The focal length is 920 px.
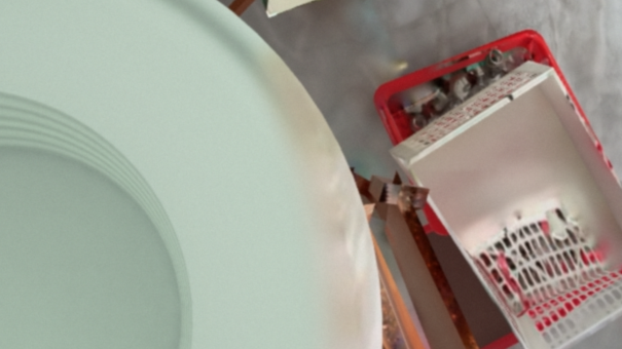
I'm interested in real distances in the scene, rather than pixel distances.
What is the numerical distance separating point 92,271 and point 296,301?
0.226 meters

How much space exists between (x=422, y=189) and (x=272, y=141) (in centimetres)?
36.8

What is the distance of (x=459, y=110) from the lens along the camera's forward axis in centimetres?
152.7

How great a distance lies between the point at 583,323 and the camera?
154.7 cm

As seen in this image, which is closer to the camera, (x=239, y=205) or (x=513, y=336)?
(x=239, y=205)

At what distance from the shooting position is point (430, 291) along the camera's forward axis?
104.9cm

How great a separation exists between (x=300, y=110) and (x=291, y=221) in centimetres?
8.1

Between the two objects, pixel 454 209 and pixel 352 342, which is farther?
pixel 454 209

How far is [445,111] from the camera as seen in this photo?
1.647 m

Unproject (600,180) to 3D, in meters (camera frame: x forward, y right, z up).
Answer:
(1.573, 0.496, -0.010)

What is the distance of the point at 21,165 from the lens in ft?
2.494

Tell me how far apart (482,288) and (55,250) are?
1052 mm

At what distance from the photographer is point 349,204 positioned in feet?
2.079

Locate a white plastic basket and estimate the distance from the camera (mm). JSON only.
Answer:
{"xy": [576, 208], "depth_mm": 1625}

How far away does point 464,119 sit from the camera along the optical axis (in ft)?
4.778

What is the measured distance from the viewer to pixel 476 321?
164.9 centimetres

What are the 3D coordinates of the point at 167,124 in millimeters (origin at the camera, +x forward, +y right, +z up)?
(613, -96, 33)
